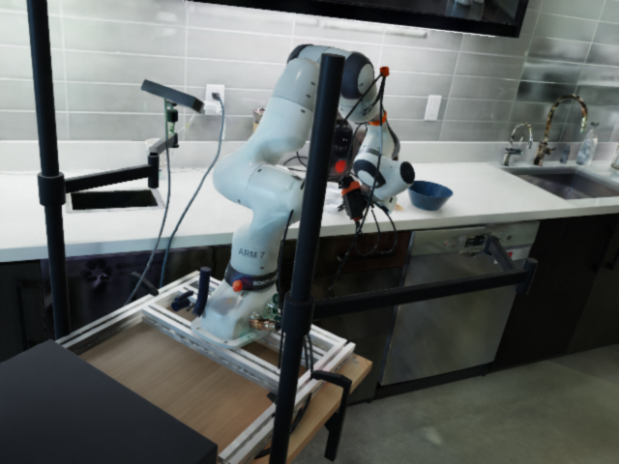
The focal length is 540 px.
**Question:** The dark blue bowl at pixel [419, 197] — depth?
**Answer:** 195cm.

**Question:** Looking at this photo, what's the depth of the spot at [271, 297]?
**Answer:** 127cm.

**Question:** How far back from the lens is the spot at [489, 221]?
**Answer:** 205cm.

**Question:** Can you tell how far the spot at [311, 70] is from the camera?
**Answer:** 116cm.

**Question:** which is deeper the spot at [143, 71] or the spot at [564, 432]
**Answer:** The spot at [564, 432].

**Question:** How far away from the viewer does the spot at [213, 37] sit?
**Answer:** 193cm.

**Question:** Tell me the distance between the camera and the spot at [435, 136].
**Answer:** 253cm.

